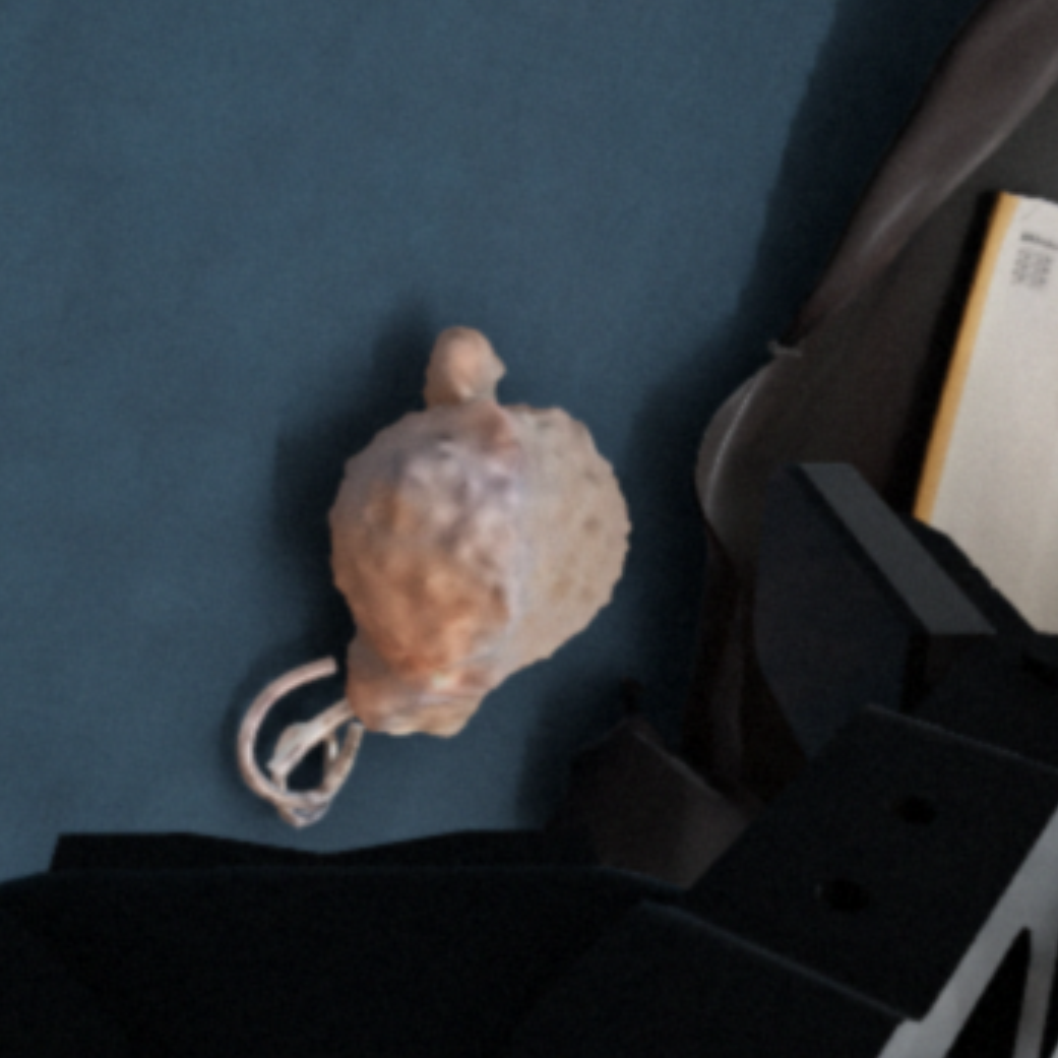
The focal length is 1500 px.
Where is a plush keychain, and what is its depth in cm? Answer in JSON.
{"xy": [464, 541], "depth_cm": 27.8}
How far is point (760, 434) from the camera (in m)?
0.399
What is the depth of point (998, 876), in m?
0.074
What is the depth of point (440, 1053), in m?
0.070
